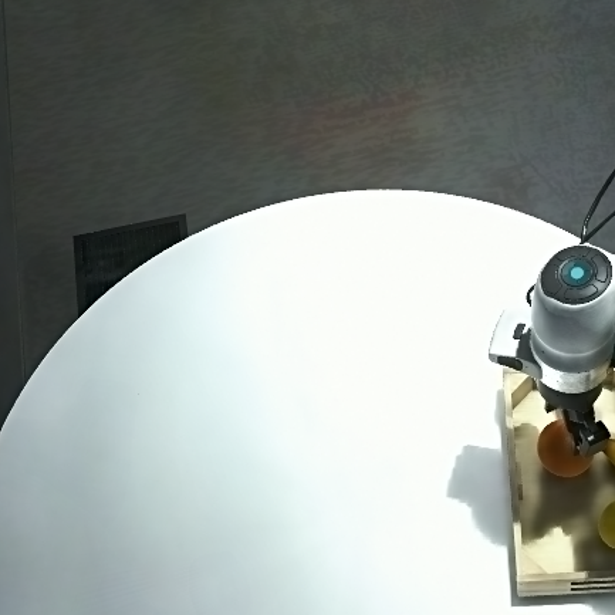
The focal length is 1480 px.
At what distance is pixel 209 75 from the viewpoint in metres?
3.205

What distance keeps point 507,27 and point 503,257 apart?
1272 millimetres

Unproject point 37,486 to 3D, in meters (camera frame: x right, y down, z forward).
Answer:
(-0.351, 0.233, 1.936)

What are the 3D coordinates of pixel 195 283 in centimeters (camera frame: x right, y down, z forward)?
(-15.5, -3.3, 205.6)

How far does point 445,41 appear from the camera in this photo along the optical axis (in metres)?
3.155

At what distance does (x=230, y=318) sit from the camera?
6.622ft

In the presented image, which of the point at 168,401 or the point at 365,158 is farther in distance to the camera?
the point at 365,158

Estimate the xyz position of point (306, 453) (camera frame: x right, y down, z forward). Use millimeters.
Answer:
(-2, 188, 1901)

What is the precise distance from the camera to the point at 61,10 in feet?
11.042

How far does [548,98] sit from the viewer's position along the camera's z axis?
3.040m

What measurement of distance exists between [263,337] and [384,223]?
0.236 metres

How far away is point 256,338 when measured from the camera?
1997mm

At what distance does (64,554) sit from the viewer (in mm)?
1882

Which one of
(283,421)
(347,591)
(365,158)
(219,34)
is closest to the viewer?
(347,591)

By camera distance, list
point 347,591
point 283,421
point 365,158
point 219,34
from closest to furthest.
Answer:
point 347,591
point 283,421
point 365,158
point 219,34

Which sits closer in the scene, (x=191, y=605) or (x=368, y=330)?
(x=191, y=605)

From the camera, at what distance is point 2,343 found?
9.145ft

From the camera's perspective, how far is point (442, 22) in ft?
10.444

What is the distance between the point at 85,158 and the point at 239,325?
1.241 meters

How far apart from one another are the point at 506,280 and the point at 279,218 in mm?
336

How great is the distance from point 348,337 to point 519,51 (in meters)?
1.331

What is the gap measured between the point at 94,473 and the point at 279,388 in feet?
0.868

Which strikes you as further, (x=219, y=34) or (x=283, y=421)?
(x=219, y=34)
